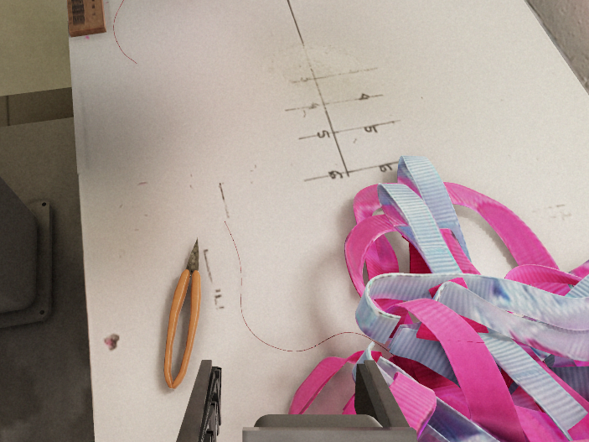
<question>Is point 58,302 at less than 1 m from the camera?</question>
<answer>Yes</answer>
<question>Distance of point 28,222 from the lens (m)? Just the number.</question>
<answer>0.650</answer>
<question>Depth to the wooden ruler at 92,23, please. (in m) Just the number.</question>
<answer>0.435</answer>
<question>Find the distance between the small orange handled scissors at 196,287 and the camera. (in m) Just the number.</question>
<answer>0.323</answer>
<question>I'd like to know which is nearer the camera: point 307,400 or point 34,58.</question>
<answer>point 307,400</answer>
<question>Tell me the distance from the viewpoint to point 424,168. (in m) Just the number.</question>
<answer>0.360</answer>
